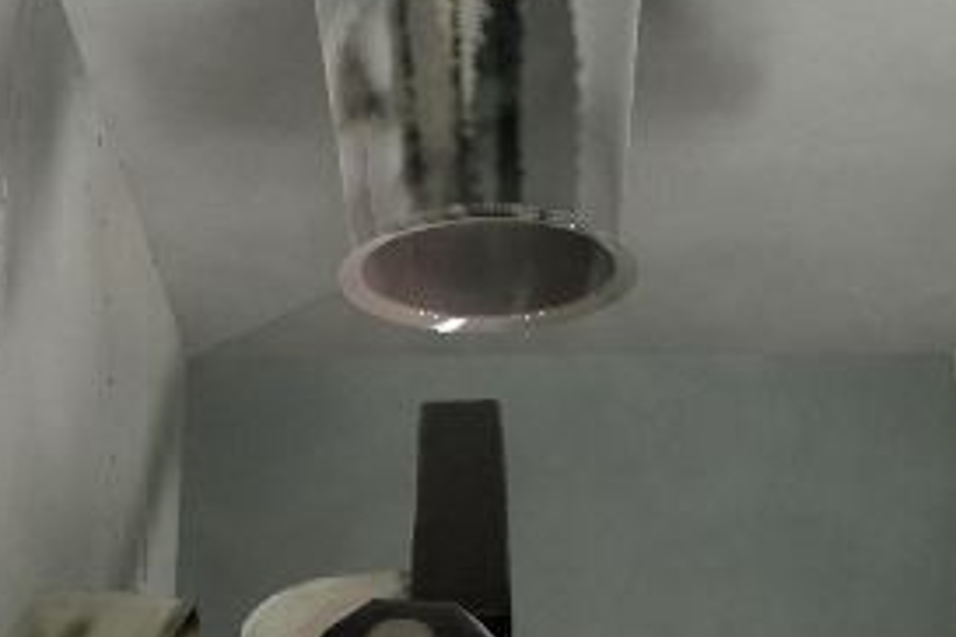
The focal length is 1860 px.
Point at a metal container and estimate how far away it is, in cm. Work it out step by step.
Pixel: (449, 208)
Edges: (333, 108), (629, 108)
Apparent span = 629 − 333 = 296 px
Real span ≈ 5.5 cm
Depth = focal length × real span / apparent span = 1860 × 5.5 / 296 = 34.6 cm
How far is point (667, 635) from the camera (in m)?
0.544
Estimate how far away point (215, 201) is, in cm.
46.8
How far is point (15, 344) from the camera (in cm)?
33.5
